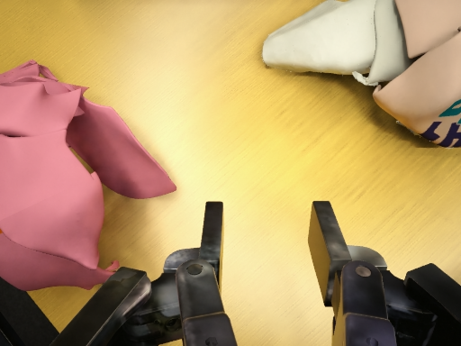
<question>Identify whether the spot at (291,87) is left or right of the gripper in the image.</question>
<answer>Right</answer>
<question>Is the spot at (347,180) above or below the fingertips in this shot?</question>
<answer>Above</answer>
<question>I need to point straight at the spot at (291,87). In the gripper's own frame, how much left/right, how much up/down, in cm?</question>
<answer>4.8 centimetres right / 2.3 centimetres down</answer>
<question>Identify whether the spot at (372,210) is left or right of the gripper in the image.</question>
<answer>Right</answer>
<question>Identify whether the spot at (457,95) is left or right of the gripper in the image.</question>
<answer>Right</answer>
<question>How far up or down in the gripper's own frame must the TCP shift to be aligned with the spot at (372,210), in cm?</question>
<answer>12.2 centimetres down</answer>
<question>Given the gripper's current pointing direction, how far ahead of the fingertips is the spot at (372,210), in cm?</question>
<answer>18.7 centimetres</answer>
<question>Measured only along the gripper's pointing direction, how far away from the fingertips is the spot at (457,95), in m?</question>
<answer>0.143 metres</answer>
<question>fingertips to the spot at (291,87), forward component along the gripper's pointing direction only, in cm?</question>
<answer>26.3 centimetres</answer>
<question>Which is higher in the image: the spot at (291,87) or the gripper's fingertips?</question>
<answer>The spot at (291,87)</answer>
